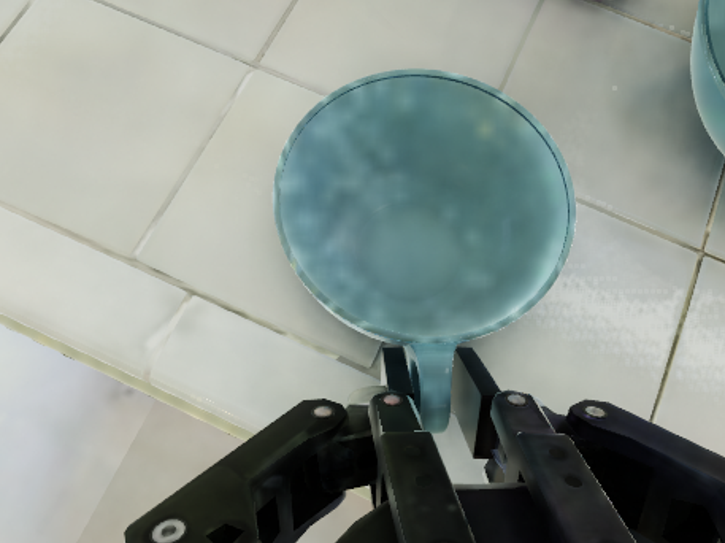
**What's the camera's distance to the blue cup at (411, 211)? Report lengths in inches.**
About 8.4 inches

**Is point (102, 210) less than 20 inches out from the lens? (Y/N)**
Y

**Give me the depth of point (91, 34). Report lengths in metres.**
About 0.250 metres

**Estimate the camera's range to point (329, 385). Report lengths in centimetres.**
About 18.6 centimetres

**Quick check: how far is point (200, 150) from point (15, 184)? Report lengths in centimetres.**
About 8.2 centimetres

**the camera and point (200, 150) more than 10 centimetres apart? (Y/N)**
Y

